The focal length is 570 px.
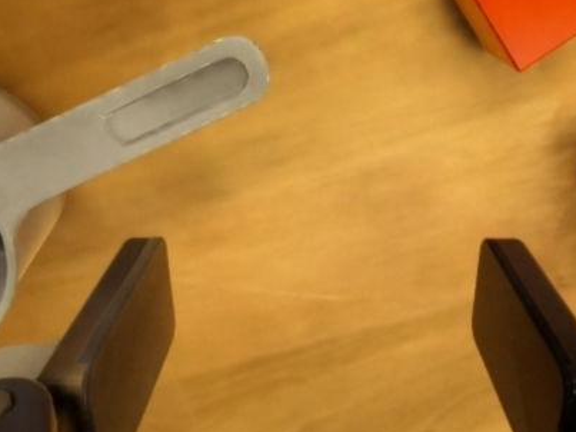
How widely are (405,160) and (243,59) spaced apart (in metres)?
0.095

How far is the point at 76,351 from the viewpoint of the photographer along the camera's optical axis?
0.075m

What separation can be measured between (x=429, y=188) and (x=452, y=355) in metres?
0.086

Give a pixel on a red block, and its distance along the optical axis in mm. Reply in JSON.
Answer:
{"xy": [523, 12], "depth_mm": 162}

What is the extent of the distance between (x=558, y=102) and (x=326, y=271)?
0.114 m

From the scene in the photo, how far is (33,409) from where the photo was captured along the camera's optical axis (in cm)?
6.4

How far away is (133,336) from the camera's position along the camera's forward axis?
0.291 ft

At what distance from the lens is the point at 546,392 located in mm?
75

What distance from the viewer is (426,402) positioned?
0.907ft

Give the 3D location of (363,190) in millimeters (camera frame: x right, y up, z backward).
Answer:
(31, 11, -225)

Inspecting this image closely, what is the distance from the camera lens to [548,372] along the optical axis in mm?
74

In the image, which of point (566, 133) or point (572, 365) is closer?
point (572, 365)

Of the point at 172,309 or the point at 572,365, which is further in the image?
the point at 172,309

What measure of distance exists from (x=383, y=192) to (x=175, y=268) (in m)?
0.092

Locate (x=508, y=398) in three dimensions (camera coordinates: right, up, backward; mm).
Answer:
(35, -28, -90)

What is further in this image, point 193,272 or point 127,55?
point 193,272

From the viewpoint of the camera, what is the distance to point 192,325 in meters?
0.255

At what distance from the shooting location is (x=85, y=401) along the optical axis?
0.072 meters
